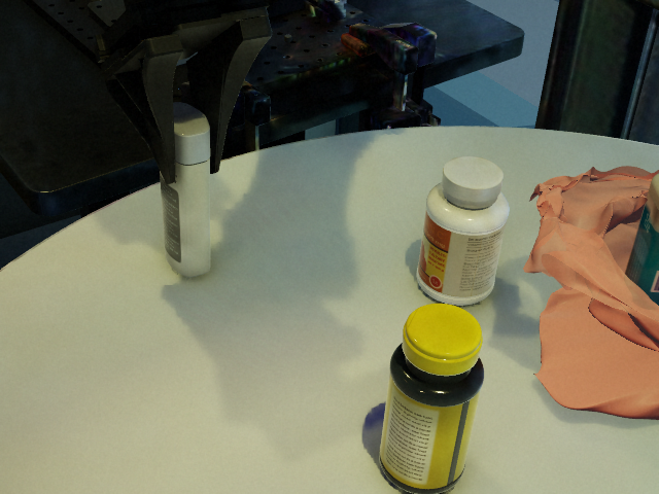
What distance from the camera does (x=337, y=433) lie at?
55.9 cm

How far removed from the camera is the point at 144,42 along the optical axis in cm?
51.9

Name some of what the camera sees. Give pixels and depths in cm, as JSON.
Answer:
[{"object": "white bottle", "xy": [177, 196], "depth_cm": 62.6}]

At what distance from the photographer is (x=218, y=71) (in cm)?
58.3

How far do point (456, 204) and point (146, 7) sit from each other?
232 mm

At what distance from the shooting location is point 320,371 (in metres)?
0.600

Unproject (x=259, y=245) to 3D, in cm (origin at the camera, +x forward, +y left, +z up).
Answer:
(70.0, 5.2, 0.1)

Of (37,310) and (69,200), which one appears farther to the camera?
(69,200)

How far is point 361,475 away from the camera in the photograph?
0.535 meters

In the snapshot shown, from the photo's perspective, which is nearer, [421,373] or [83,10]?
[421,373]

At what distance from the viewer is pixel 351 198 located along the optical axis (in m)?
0.755

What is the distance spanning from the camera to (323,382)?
1.943ft

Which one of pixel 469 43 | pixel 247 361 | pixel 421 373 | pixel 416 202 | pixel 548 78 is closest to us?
pixel 421 373

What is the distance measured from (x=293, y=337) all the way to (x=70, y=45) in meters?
0.550

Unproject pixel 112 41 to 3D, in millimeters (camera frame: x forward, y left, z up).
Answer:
(579, 135, 128)

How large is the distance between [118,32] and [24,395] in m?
0.229

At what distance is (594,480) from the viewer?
21.31 inches

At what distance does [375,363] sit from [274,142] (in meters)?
0.507
